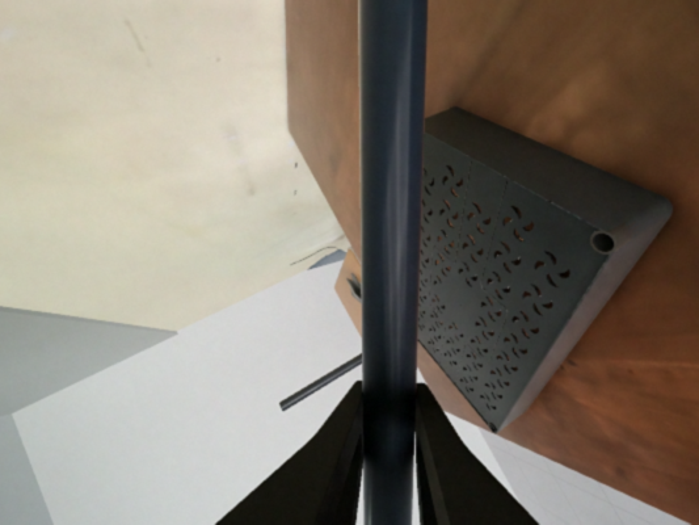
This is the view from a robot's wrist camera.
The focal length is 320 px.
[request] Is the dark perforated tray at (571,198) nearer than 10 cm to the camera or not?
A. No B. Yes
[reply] A
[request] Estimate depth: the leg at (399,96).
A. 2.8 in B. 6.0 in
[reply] A
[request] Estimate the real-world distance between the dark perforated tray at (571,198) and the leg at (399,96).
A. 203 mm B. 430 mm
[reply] A
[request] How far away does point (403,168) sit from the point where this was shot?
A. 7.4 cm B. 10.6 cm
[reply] A
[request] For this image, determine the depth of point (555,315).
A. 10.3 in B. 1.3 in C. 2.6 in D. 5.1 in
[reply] A
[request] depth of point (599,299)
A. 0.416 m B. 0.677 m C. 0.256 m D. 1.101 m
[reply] C
